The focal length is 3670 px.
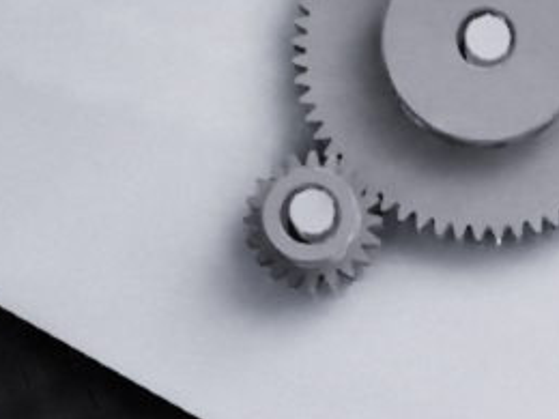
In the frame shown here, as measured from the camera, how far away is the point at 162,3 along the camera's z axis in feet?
2.008

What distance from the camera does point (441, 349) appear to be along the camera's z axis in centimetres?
60.4

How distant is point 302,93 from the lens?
0.609m

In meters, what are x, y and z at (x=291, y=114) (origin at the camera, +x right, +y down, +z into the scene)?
(0.002, -0.016, 0.609)

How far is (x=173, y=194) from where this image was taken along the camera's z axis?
23.98 inches

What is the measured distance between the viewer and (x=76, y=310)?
60.8 cm

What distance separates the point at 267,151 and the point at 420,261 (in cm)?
3.1

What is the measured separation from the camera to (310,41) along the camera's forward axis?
0.600 meters

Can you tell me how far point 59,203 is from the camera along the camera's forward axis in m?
0.610

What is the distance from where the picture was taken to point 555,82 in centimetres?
58.6

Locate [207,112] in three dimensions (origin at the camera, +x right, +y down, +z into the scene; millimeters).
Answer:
(-12, -16, 610)

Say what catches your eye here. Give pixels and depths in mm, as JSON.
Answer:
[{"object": "small grey gear", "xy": [299, 265], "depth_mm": 592}]
